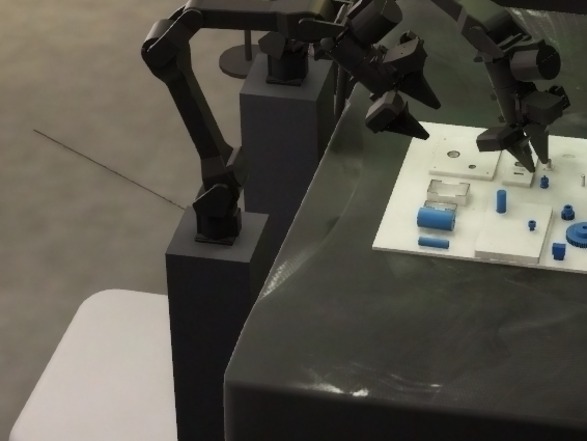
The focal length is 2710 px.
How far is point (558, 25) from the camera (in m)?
4.982
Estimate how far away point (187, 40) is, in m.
4.201
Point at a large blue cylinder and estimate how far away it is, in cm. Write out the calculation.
Location: (439, 221)
Endpoints: (416, 216), (455, 221)
Apparent size = √((455 − 416)² + (221 − 216)²) = 39 px
Actual size ≈ 6.3 cm
Distance from the camera = focal length × actual size / apparent size = 2710 × 6.3 / 39 = 437.8 cm
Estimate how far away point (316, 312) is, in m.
4.253
